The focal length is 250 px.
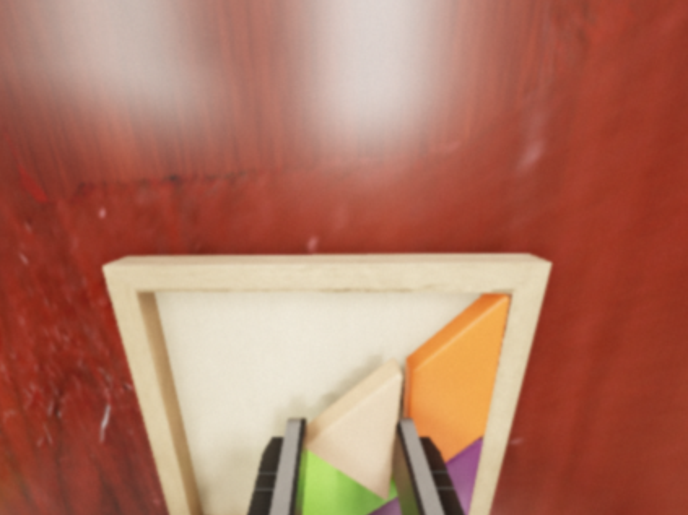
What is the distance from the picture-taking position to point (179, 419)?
0.115 m

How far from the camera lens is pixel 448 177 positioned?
9.2 cm

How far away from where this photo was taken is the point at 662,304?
0.113 metres

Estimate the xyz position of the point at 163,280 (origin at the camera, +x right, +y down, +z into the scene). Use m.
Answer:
(-0.066, 0.008, 0.086)

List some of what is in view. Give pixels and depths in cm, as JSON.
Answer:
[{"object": "light wooden tangram tray", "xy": [251, 345], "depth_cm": 10.6}]

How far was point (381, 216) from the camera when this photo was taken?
95mm

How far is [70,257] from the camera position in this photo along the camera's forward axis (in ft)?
0.309

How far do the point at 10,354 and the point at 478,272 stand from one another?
206 millimetres

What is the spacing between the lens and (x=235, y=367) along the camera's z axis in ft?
0.358

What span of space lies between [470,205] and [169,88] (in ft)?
0.378

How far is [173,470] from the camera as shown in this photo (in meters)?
0.116

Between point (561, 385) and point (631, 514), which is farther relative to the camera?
point (631, 514)

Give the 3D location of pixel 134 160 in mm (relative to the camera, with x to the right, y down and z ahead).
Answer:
(-77, -36, 84)

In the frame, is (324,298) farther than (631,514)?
No

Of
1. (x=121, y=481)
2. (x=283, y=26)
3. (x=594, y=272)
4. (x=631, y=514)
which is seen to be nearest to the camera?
(x=283, y=26)

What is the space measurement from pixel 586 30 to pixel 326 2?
84mm

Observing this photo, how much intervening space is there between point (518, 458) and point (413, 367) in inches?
3.72

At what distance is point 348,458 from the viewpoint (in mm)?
97
